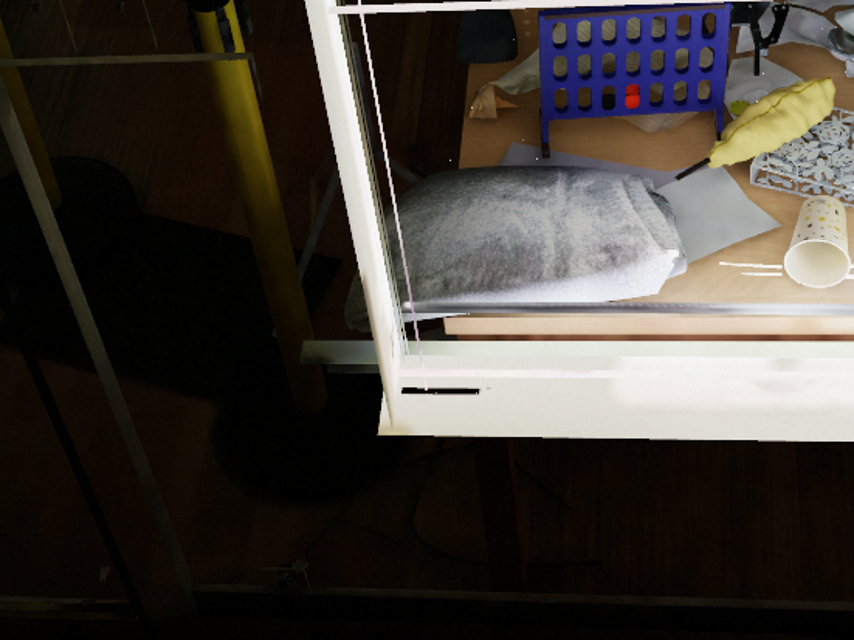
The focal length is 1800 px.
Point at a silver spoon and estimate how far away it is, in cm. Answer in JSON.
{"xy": [853, 53], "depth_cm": 270.9}
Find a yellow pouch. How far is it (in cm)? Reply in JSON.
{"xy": [783, 113], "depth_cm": 254.0}
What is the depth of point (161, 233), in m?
3.713
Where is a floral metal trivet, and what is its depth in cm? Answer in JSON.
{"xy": [840, 175], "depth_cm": 251.1}
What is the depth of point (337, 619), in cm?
305.4
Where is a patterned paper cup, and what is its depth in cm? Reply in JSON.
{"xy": [814, 267], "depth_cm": 245.2}
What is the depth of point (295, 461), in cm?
323.5
